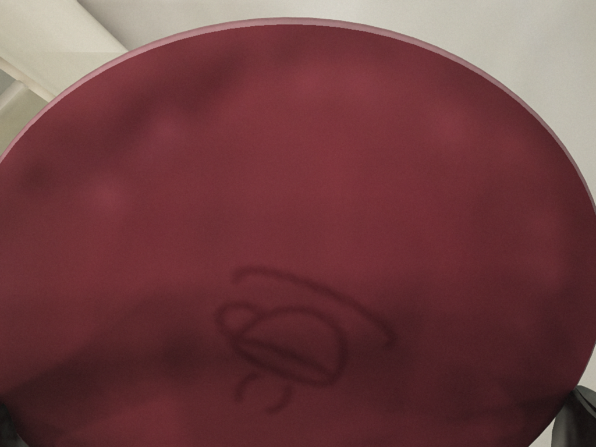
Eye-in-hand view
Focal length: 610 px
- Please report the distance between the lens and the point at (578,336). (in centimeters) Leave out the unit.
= 8.9
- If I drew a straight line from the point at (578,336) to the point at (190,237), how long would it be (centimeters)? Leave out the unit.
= 5.8
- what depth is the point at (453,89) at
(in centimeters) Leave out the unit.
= 7.0
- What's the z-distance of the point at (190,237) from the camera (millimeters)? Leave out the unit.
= 78
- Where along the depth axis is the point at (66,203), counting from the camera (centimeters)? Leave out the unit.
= 7.5
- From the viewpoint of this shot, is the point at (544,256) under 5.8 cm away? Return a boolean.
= False
